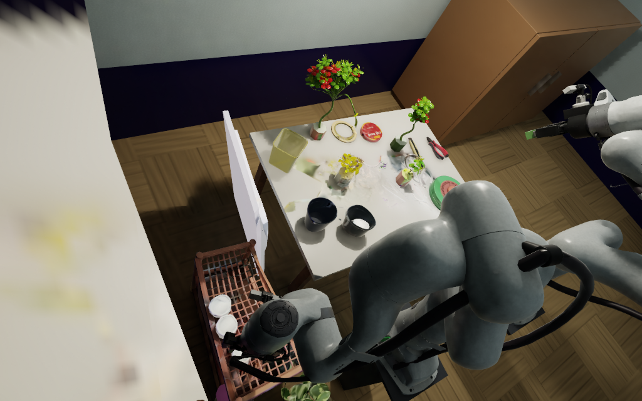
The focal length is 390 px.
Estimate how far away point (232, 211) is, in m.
1.603
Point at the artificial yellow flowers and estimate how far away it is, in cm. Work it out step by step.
Location: (342, 179)
Endpoints: (338, 185), (354, 156)
Size in pixels = √((354 − 338)² + (185 − 156)²) = 33 px
True size ≈ 11.6 cm
Distance = focal length × true size / size in pixels = 390 × 11.6 / 33 = 137.1 cm
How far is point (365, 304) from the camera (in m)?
0.621
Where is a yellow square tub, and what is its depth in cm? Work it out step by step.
Location: (288, 140)
Endpoints: (275, 167), (296, 132)
Size in pixels = √((296 − 275)² + (167 − 132)²) = 41 px
True size ≈ 13.5 cm
Distance = focal length × true size / size in pixels = 390 × 13.5 / 41 = 128.4 cm
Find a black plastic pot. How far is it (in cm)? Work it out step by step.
Location: (350, 230)
Endpoints: (348, 208), (366, 233)
Size in pixels = √((366 − 348)² + (233 − 208)²) = 31 px
True size ≈ 9.8 cm
Distance = focal length × true size / size in pixels = 390 × 9.8 / 31 = 123.3 cm
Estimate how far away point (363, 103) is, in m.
2.208
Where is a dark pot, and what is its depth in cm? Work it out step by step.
Location: (323, 208)
Endpoints: (321, 197), (321, 230)
Size in pixels = 230 − 197 = 33 px
True size ≈ 10.3 cm
Distance = focal length × true size / size in pixels = 390 × 10.3 / 33 = 121.7 cm
